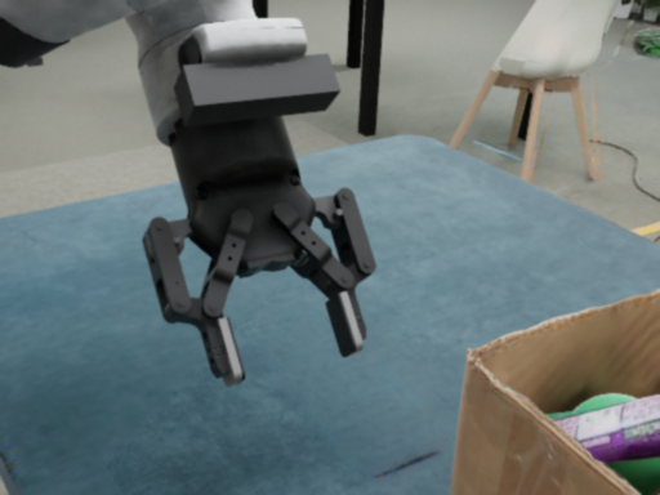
Q1. Estimate how far from the lens the point at (248,83) is. (Unit: centimetres)
A1. roughly 48.8 centimeters

Q2. Please tell me the depth of the point at (201,235) as seen from the camera. (Unit: centimetres)
A2. roughly 52.2 centimeters

Q3. Not the pixel distance, the real one: how far is the point at (339,273) from the point at (321,90) in centimetres?
A3. roughly 11.5 centimeters

Q4. What's the length of the vector from the point at (239,147) to the point at (201,235) in centimetres?
A4. roughly 5.7 centimeters

